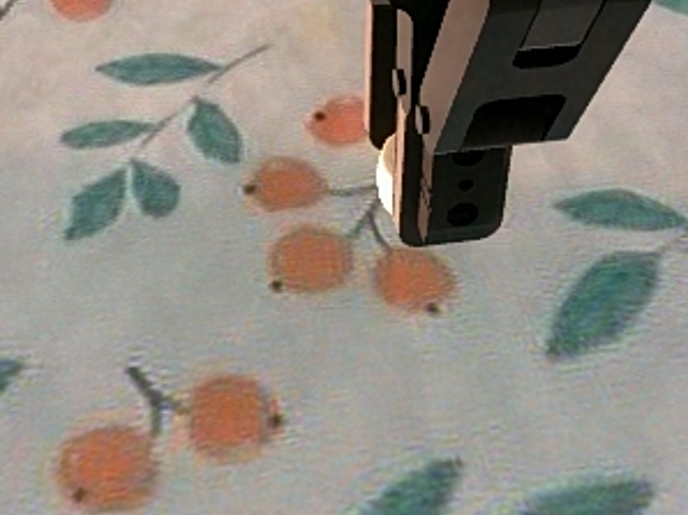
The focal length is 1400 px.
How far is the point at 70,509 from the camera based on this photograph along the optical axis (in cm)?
30.0

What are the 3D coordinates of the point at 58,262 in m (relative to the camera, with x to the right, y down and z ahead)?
(-0.070, 0.001, 0.351)

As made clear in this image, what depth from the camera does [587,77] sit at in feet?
0.717

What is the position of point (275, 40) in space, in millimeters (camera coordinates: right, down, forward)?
(-19, -62, 411)

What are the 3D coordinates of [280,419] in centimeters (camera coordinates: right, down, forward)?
(-1.4, 3.7, 31.7)

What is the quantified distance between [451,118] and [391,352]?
114 millimetres

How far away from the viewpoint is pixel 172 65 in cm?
40.3

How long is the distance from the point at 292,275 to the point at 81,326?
0.170 feet

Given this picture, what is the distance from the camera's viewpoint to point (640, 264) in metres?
0.352

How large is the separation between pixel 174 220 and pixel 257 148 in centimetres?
3.4

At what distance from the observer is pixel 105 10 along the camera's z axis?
41.8cm

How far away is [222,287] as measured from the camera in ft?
1.132

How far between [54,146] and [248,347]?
0.088 metres

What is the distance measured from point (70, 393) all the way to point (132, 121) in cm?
9.4

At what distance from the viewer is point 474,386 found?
0.324 meters

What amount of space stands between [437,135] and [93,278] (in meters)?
0.139

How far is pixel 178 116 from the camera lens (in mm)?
389

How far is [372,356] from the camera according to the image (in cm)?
33.0
